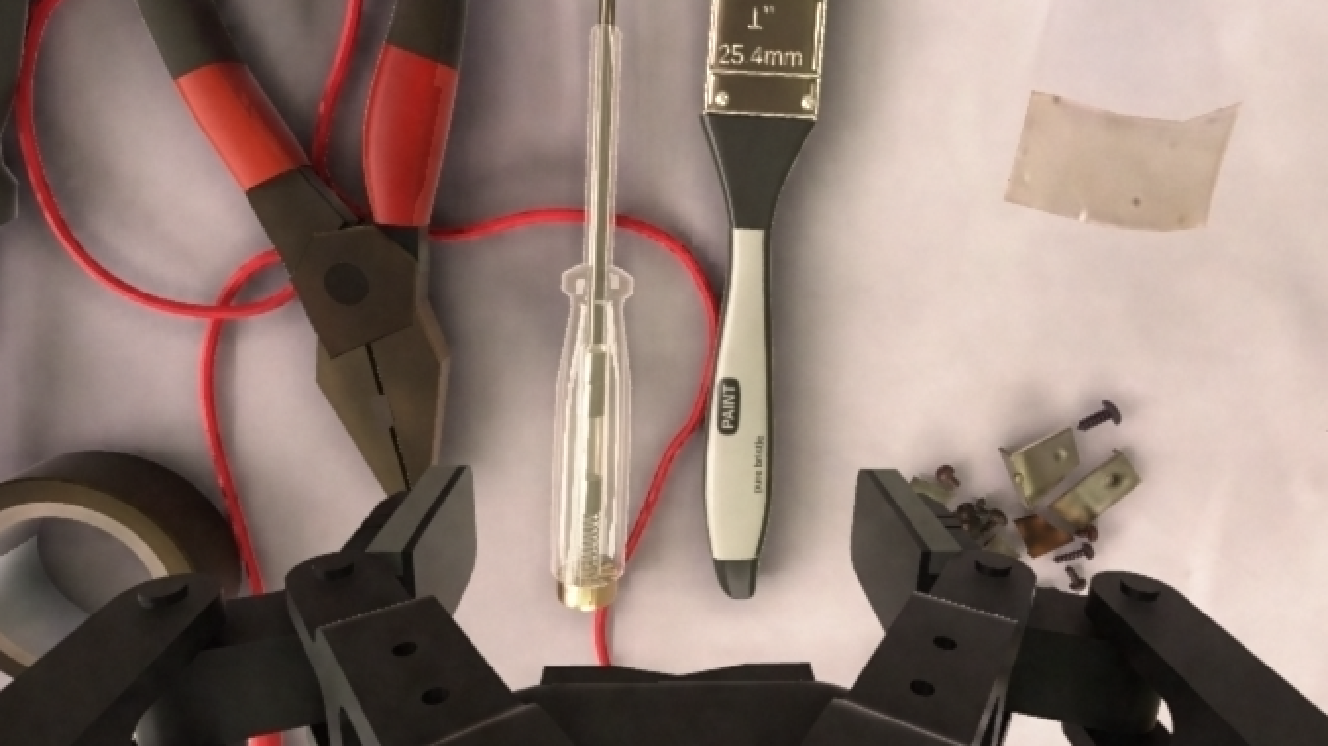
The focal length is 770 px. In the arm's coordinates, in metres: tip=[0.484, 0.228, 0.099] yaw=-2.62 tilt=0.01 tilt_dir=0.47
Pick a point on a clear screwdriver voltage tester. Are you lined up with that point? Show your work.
Clear screwdriver voltage tester: pixel (580, 446)
Going straight down, the gripper lands at: (666, 421)
Error right in the picture ≈ -0.021 m
Error up in the picture ≈ 0.000 m
Picture right, in the arm's axes = (cos(yaw), sin(yaw)) = (cos(-2.62), sin(-2.62)) = (-0.867, -0.498)
Picture up, in the arm's axes = (-sin(yaw), cos(yaw)) = (0.498, -0.867)
Move = error right × picture right + error up × picture up = -0.021 × (-0.867, -0.498) + 0.000 × (0.498, -0.867) = (0.018, 0.010) m
Goal = tip + move = (0.484, 0.228) + (0.018, 0.010) = (0.502, 0.238) m
Distance to move = √(0.018² + 0.010²) = 0.021 m
Lined up (within 0.02 m)? 0.021 ≥ 0.02, so no
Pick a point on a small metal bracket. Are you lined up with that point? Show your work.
Small metal bracket: pixel (1116, 474)
Going straight down, the gripper lands at: (666, 421)
Error right in the picture ≈ 0.127 m
Error up in the picture ≈ -0.012 m
Picture right, in the arm's axes = (cos(yaw), sin(yaw)) = (cos(-2.62), sin(-2.62)) = (-0.867, -0.498)
Picture up, in the arm's axes = (-sin(yaw), cos(yaw)) = (0.498, -0.867)
Move = error right × picture right + error up × picture up = 0.127 × (-0.867, -0.498) + (-0.012) × (0.498, -0.867) = (-0.116, -0.053) m
Goal = tip + move = (0.484, 0.228) + (-0.116, -0.053) = (0.368, 0.175) m
Distance to move = √((-0.116)² + (-0.053)²) = 0.128 m
Lined up (within 0.02 m)? 0.128 ≥ 0.02, so no
